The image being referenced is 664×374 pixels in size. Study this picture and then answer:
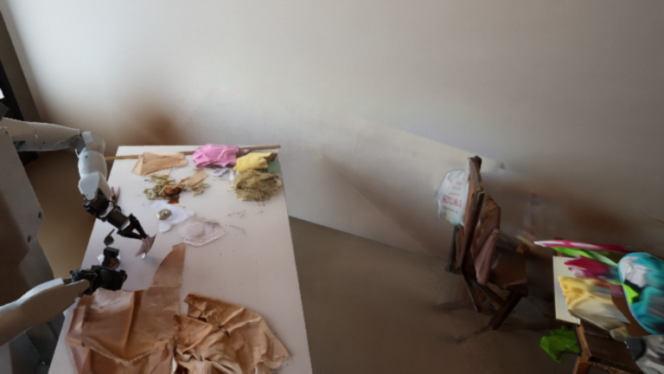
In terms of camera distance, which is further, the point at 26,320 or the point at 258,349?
the point at 258,349

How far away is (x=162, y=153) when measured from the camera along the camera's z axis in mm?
2451

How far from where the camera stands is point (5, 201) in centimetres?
142.1

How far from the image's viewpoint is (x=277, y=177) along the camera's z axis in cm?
240.1

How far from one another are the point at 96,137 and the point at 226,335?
1.072 m

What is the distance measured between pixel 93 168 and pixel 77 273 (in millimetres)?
612

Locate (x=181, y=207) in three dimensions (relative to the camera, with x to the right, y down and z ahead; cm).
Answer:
(-74.5, 10.1, 215.6)

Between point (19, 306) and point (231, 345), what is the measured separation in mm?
691

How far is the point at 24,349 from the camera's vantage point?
2008mm

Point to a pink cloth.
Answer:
(214, 157)

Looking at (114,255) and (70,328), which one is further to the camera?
(70,328)

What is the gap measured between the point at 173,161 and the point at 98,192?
697 mm

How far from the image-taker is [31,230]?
159.1 centimetres

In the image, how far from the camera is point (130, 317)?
167.6 centimetres

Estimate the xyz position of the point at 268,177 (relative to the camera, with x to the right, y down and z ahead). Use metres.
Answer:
(-0.344, -0.054, 2.351)

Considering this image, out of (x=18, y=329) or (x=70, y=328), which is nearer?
(x=18, y=329)

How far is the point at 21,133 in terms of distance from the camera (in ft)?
5.352

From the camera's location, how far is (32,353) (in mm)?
2051
